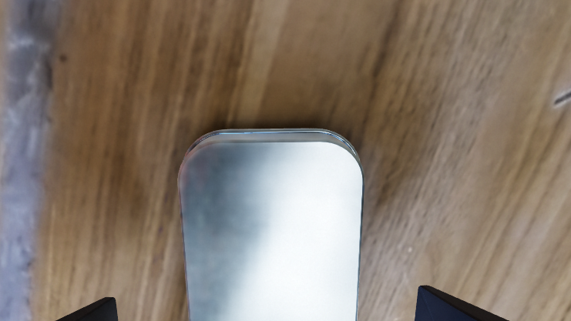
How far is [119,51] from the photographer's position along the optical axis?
0.360 ft

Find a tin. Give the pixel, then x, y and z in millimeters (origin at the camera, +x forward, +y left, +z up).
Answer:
[279, 205], at (105, 2, -14)

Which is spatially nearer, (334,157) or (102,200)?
(334,157)

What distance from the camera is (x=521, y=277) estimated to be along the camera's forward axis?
14.2 cm

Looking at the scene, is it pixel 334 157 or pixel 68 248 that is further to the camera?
pixel 68 248

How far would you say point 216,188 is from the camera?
0.10 meters

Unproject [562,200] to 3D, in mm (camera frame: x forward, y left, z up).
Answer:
(132, -108, -15)

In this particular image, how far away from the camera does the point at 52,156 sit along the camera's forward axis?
0.12 m

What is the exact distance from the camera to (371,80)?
0.12m

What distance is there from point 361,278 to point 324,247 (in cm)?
4.0

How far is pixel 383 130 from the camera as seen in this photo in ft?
0.40

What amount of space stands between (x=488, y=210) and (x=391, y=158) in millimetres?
46

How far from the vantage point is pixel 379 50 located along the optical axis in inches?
4.47

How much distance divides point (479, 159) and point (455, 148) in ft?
0.04

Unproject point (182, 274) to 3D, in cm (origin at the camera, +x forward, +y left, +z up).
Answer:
(13.5, 4.4, -4.7)

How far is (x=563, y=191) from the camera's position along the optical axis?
0.13m

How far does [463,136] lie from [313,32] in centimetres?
6.8
